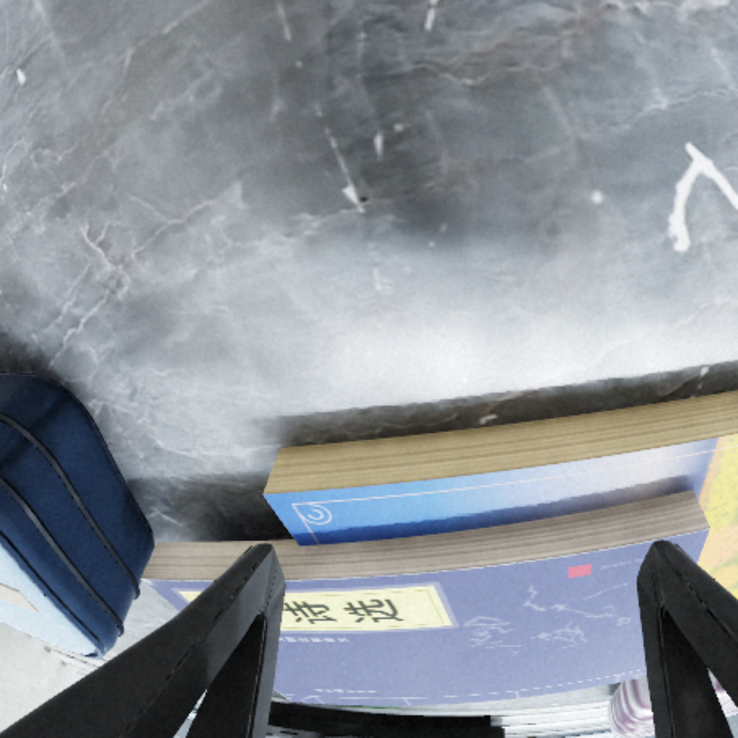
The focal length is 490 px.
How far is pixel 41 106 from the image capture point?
0.097m

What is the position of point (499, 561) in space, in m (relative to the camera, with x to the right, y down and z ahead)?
(0.033, 0.052, 0.120)

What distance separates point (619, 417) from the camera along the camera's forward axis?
11.9 centimetres

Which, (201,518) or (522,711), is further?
(522,711)

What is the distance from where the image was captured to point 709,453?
0.346ft

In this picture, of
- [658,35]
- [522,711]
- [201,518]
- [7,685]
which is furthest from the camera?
[7,685]

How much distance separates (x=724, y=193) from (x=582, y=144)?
1.45 inches

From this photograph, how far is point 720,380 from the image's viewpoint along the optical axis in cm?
11.2

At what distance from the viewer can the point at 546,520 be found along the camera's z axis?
0.126 meters

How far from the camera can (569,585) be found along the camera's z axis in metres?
0.124

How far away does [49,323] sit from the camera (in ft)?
0.440

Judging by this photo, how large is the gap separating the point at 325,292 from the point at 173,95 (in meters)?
0.060

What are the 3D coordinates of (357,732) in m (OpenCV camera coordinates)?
(-0.019, 0.250, 0.276)

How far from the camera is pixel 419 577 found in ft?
0.417

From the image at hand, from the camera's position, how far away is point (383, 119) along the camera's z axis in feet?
0.301

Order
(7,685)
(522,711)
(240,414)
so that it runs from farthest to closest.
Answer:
(7,685) → (522,711) → (240,414)

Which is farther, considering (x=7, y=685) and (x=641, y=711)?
(x=7, y=685)

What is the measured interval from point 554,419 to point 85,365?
0.471 feet

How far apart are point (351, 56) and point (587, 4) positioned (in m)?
0.049

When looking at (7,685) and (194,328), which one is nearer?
(194,328)

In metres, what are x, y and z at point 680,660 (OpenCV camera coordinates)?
(0.060, 0.060, 0.072)

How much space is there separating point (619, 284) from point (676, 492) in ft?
0.210

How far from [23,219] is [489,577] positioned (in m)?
0.168
